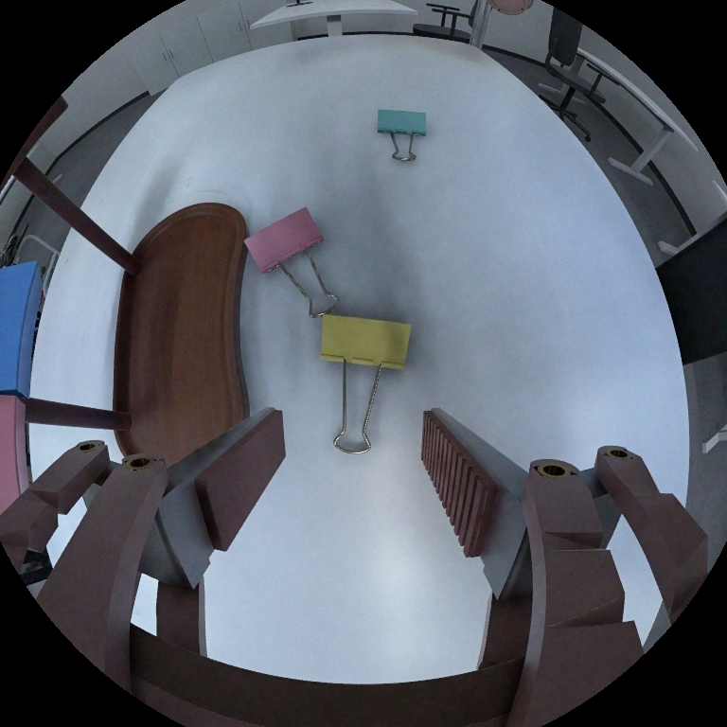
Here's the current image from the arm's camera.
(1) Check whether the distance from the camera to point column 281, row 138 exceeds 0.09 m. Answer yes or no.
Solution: yes
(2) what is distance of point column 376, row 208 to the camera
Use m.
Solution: 0.196 m
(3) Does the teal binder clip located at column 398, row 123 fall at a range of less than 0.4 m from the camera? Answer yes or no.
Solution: yes
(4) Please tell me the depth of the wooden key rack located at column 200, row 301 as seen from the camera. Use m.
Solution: 0.177 m
